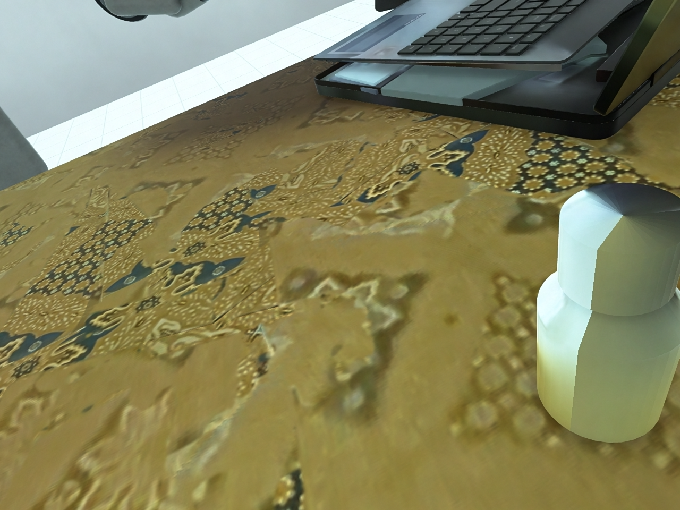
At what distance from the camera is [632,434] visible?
11.8cm

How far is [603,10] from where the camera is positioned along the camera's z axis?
0.965ft

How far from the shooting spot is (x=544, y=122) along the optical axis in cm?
24.5

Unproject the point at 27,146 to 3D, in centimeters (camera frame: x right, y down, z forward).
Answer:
(-56.7, -19.6, 80.1)

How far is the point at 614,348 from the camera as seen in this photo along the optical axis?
0.321ft

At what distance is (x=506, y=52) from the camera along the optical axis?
28.4cm

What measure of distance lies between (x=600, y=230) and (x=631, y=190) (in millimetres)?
15

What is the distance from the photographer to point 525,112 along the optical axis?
0.25m

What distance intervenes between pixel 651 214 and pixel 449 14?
36.4 cm

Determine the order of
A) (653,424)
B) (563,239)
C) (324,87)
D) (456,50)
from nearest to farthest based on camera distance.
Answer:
(563,239)
(653,424)
(456,50)
(324,87)

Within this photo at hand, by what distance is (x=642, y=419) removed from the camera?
11.3cm

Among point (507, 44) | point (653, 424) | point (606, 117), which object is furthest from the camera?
point (507, 44)

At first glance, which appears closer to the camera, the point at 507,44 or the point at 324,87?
the point at 507,44

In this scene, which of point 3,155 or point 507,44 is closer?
point 507,44

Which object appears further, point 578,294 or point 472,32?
point 472,32

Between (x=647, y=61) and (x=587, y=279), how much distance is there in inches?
6.69

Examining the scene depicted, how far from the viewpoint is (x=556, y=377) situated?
11.6 cm

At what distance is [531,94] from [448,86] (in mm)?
55

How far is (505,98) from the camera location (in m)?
0.27

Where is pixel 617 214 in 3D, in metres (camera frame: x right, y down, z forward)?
(0.058, -0.009, 0.092)

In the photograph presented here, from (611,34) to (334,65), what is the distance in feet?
0.72

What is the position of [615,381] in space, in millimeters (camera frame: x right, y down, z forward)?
(64, 30, 103)
